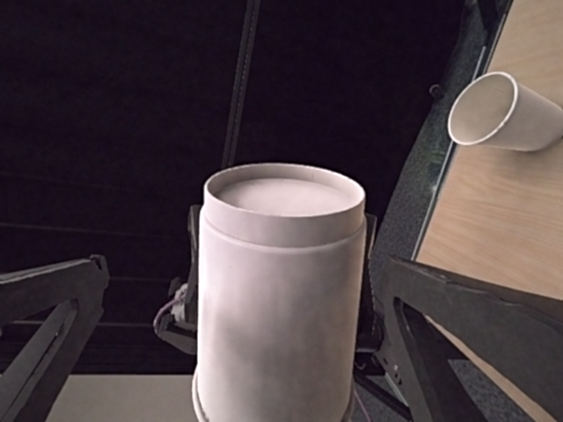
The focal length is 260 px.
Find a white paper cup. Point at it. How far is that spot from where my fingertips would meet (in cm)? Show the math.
Where the fingertips would meet: at (242, 273), depth ≈ 8.5 cm
White paper cup: at (255, 236), depth ≈ 7.7 cm
Forward = object depth - fingertip depth = 7.7 - 8.5 = -0.8 cm
Right of the fingertips ≈ 0.5 cm
Down from the fingertips ≈ -1.3 cm
Straight-line distance = √(forward² + right² + down²) = √((-0.8)² + 0.5² + (-1.3)²) = 1.6 cm
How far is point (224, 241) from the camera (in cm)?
8.1
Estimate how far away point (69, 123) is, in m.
1.237
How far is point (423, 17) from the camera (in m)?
1.360
